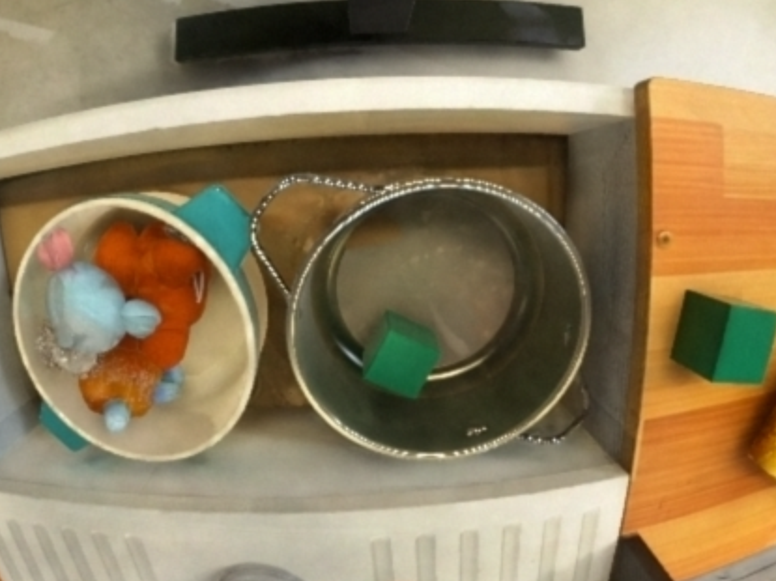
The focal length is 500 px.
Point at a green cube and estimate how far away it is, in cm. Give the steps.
Position in the image: (395, 342)
Edges: (385, 387), (417, 323)
Size in pixels = sqrt((417 - 385)**2 + (387 - 323)**2) = 72 px
Real size ~ 3.7 cm
Depth = focal length * real size / size in pixels = 500 * 3.7 / 72 = 25.7 cm
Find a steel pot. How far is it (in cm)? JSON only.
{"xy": [520, 273], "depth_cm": 26.7}
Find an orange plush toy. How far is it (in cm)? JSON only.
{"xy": [182, 269], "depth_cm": 18.7}
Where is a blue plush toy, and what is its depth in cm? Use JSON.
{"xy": [88, 322], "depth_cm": 17.8}
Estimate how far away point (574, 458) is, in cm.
22.1
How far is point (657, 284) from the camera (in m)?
0.178
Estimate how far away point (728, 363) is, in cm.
15.6
